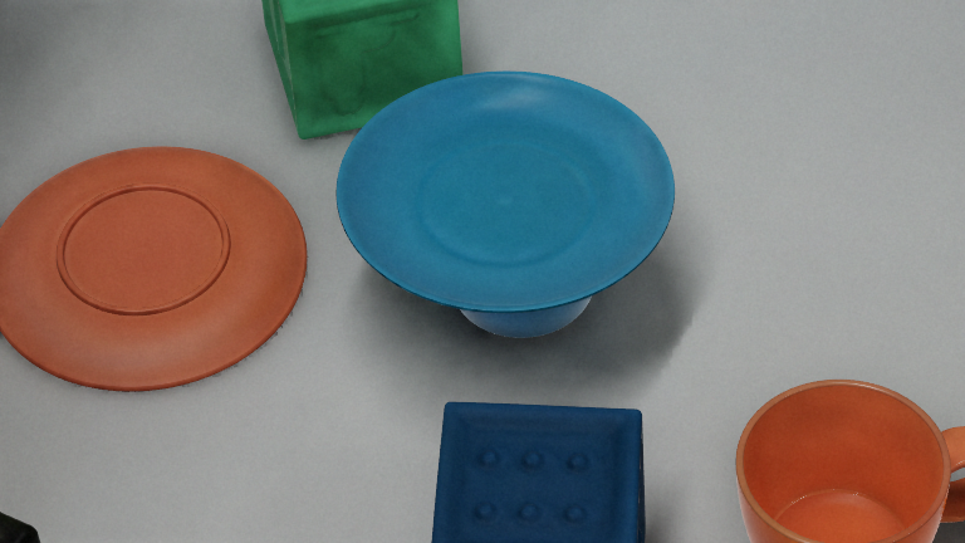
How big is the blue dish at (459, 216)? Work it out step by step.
Actual span ≈ 9.8 cm
Edges: (337, 201), (674, 183)
Span in pixels = √((674 − 337)² + (201 − 183)²) = 337 px
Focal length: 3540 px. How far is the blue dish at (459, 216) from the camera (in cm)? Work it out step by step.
Distance = focal length × actual span / span in pixels = 3540 × 9.8 / 337 = 102.9 cm
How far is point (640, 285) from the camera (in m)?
1.065
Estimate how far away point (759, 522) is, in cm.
95.6
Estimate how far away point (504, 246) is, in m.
1.016
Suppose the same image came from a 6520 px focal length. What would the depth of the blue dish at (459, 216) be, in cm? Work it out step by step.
Distance = focal length × actual span / span in pixels = 6520 × 9.8 / 337 = 189.6 cm
